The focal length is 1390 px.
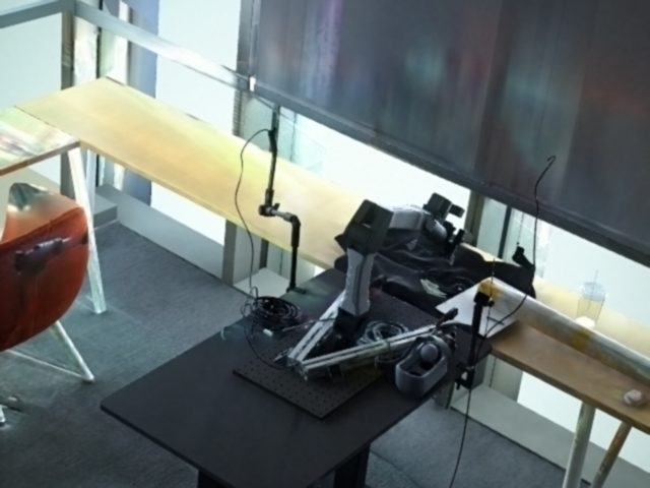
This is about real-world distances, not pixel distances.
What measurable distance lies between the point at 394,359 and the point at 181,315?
1.629 metres

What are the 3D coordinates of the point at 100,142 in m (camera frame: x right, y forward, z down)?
(-0.803, 4.945, -0.361)

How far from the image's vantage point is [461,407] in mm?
4942

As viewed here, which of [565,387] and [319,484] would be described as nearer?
[565,387]

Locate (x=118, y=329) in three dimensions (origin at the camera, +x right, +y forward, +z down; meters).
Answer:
(-0.771, 5.172, 0.320)

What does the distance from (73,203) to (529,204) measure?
5.035 feet

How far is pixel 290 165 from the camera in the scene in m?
4.942

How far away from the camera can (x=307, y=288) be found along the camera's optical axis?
13.623 feet

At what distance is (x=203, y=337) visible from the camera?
5.187m

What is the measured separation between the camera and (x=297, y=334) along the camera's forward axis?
390.7 cm

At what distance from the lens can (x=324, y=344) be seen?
388.0cm

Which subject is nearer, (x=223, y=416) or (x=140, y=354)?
(x=223, y=416)

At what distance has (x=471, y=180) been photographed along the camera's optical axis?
14.848 ft

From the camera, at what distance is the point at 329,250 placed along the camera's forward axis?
14.568ft

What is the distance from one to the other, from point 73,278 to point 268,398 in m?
1.237

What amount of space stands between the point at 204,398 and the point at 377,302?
0.707 meters

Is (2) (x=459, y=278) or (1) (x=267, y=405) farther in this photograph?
(2) (x=459, y=278)
